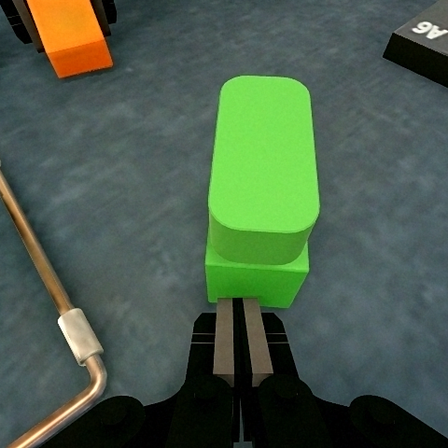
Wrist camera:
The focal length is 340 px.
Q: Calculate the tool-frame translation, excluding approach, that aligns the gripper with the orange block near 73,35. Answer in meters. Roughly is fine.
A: Shift 0.09m to the left and 0.11m up.
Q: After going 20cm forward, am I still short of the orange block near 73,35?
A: No
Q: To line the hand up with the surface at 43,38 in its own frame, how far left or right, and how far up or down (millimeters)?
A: It's 100mm to the left and 104mm up.
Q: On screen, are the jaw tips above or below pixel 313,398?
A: In the shot, the jaw tips are above pixel 313,398.
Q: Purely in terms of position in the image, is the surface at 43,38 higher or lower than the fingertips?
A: In the image, the surface at 43,38 appears higher than the fingertips.
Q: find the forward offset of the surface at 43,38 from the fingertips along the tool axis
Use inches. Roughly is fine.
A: I'd say 4in.
